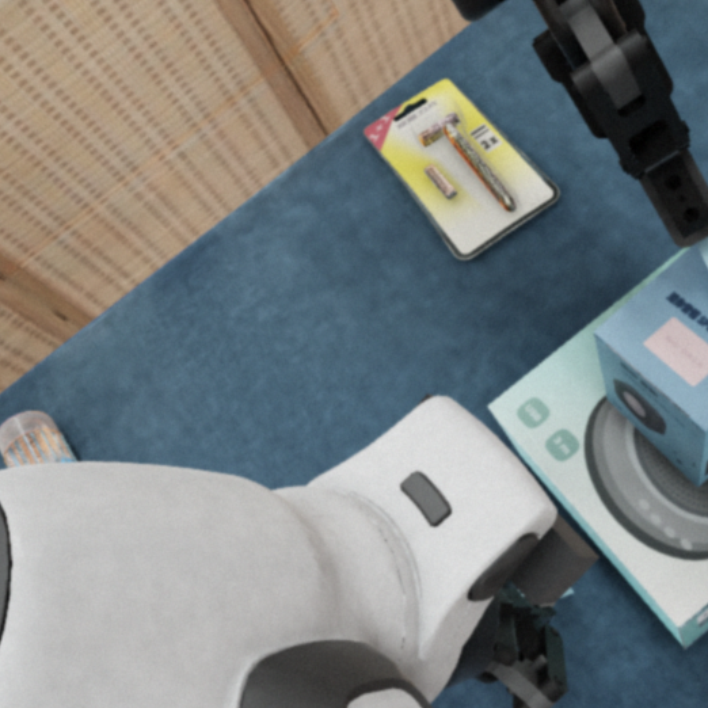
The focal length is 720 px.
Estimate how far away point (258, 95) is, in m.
1.047
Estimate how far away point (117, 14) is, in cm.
86.9
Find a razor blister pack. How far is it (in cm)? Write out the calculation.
Position in the image: (449, 167)
Opposite edges: (414, 199), (502, 132)
Apparent size = sqrt((502 - 414)**2 + (199 - 132)**2) = 111 px
True size ~ 9.9 cm
Distance from the camera = focal length * true size / apparent size = 720 * 9.9 / 111 = 64.2 cm
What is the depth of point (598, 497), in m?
0.400
